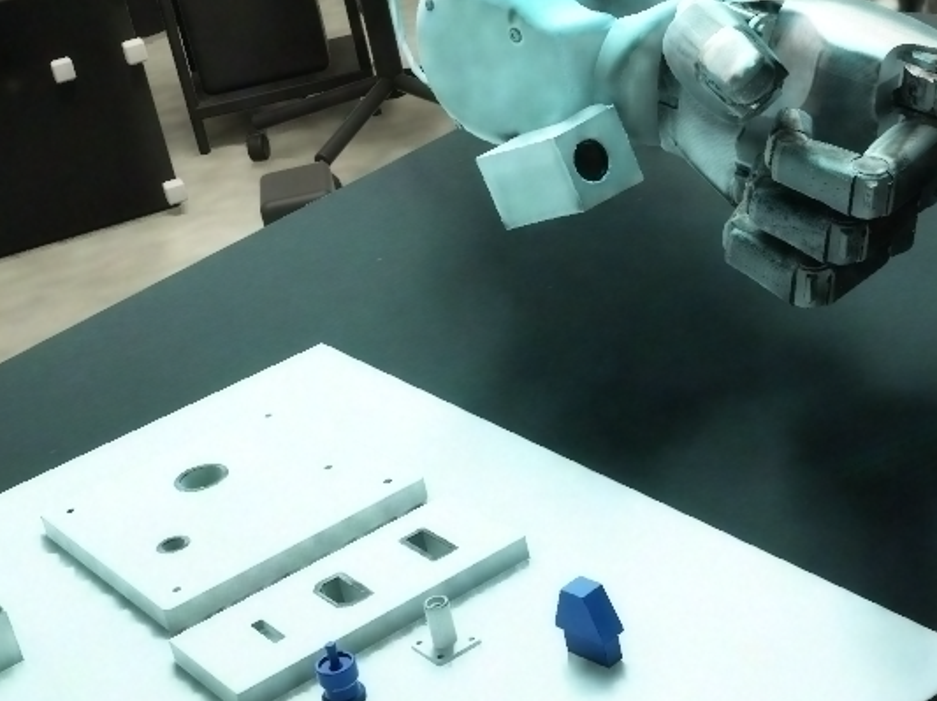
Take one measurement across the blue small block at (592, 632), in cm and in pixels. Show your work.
True span ~ 2.9 cm
Opposite edges: (568, 583), (610, 667)
Span in pixels = sqrt((610 - 568)**2 + (667 - 583)**2) = 94 px
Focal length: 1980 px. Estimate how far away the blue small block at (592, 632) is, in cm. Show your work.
Depth = focal length * true span / span in pixels = 1980 * 2.9 / 94 = 61.1 cm
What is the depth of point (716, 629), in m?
0.621
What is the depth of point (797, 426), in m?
0.740
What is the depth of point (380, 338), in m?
0.885
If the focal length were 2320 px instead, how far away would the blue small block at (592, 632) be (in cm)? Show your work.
Depth = focal length * true span / span in pixels = 2320 * 2.9 / 94 = 71.6 cm
